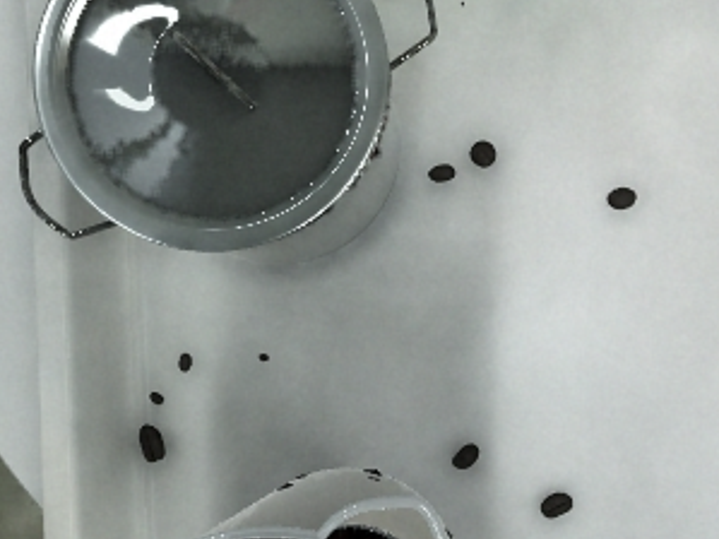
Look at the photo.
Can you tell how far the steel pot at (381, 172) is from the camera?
21.8 cm

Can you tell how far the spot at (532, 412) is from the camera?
23.3 cm

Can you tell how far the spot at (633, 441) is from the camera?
22.5 cm

